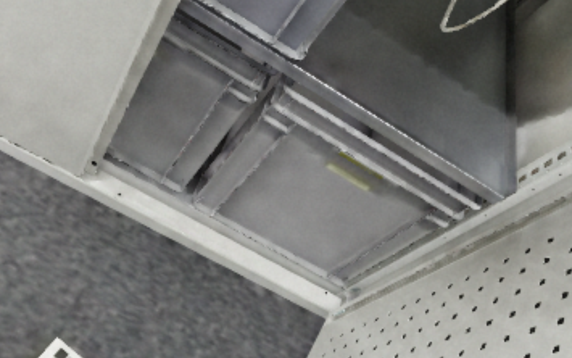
The spot at pixel (x=567, y=303) has a depth from the camera of 63.8 cm.
Seen from the camera, the spot at pixel (x=158, y=154) lies at a depth of 110.3 cm.
The spot at pixel (x=305, y=12) and the spot at pixel (x=158, y=154) are 46.8 cm apart.
How much farther the spot at pixel (x=219, y=252) is than the spot at pixel (x=305, y=12) from the camera: 44.4 cm.
The estimated depth of the spot at pixel (x=57, y=216) from the camera is 112.0 cm.
